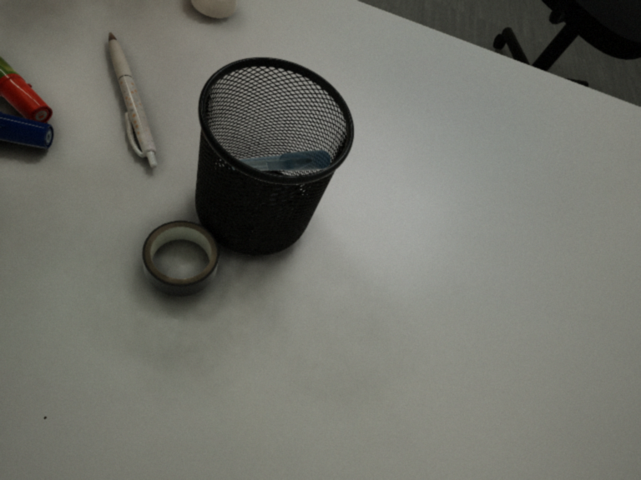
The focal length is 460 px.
**If I'm looking through this camera, how far away is the black mesh pen holder at (272, 225)?**
Around 28.9 cm.

**How far off is point (292, 265) from whoever took this picture?**
It's roughly 33.6 cm from the lens.

**Point (401, 51): less than 20 cm from camera? Write 1 for yes and 0 for no.**
0

